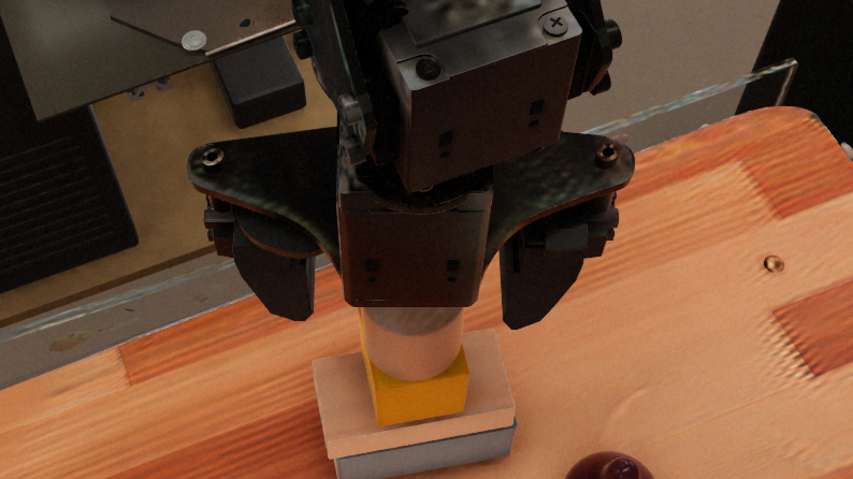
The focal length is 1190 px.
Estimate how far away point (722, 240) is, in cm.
44.7
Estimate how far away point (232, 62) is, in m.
0.928
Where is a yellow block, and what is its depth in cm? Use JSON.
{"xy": [413, 394], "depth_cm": 35.1}
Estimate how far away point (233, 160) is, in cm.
27.5
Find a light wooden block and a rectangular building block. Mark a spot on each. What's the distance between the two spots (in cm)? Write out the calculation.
Light wooden block: pixel (489, 377), depth ≈ 37.6 cm
Rectangular building block: pixel (376, 463), depth ≈ 39.1 cm
Difference across the image ≈ 4.6 cm
Depth difference = 39.1 − 37.6 = 1.5 cm
Total distance = √(difference across the image² + depth difference²) = √(4.6² + 1.5²) = 4.8 cm
